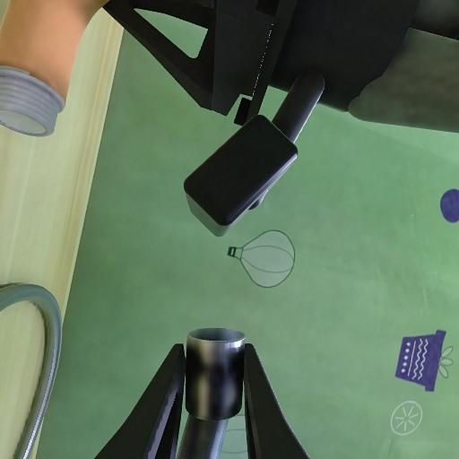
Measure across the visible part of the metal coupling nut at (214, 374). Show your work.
True size ≈ 2.1 cm
Endpoints: (185, 373), (243, 375)
Size in pixels = √((243 − 185)² + (375 − 373)²) = 58 px
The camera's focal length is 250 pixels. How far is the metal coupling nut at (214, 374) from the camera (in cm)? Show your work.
Distance from the camera = focal length × true size ÷ size in pixels = 250 × 2.1 ÷ 58 = 9.1 cm
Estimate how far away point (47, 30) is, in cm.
9.6
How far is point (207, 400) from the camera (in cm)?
8.4
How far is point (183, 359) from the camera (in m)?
0.095
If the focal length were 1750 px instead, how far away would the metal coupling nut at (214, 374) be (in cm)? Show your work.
Distance from the camera = focal length × true size ÷ size in pixels = 1750 × 2.1 ÷ 58 = 63.4 cm
